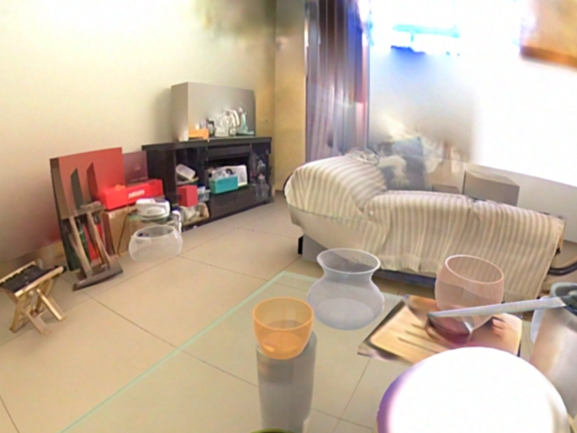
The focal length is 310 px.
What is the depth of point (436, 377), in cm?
14.9
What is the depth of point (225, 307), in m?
1.23
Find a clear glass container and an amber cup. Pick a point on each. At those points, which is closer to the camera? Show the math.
Clear glass container: pixel (351, 277), depth: about 36.3 cm
Amber cup: pixel (288, 339), depth: about 31.7 cm
Depths: 31.7 < 36.3
Closer to the camera: amber cup
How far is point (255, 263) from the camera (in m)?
1.63
